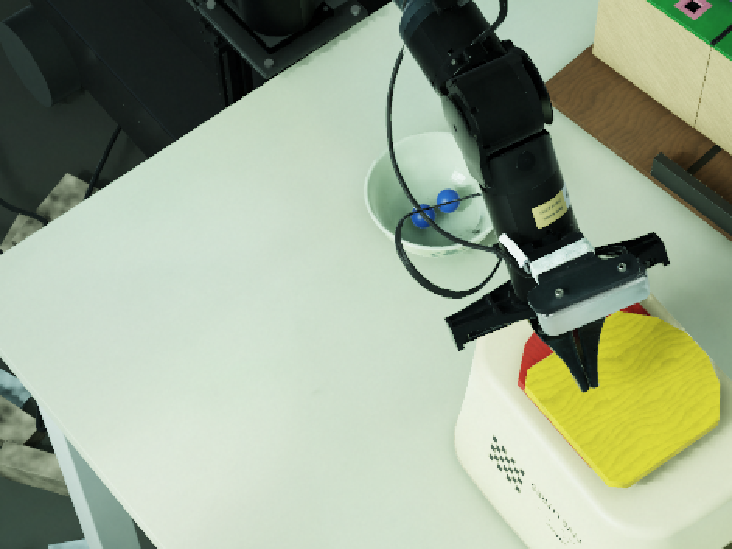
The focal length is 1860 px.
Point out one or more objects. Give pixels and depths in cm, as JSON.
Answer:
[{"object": "yellow slab", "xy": [637, 402], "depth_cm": 140.3}]

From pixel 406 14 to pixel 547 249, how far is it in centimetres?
19.1

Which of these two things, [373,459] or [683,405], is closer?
[683,405]

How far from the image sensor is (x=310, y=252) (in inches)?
66.05

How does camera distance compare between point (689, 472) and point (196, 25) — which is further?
point (196, 25)

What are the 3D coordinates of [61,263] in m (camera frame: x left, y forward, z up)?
(0.275, 1.677, 0.010)

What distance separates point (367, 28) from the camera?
181.5 cm

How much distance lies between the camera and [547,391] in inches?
55.49

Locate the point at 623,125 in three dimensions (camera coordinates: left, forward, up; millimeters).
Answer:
(-239, 1736, 139)

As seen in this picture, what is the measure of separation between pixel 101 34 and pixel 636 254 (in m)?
1.290

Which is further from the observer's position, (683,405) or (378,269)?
(378,269)

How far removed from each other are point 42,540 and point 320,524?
90.2 centimetres

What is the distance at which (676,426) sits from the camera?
139.1 centimetres

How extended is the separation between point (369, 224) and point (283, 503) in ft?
0.937

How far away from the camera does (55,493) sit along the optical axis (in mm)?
2382

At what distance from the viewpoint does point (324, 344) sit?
162.7 centimetres

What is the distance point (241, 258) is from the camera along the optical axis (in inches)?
65.97

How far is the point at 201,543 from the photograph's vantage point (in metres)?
1.529
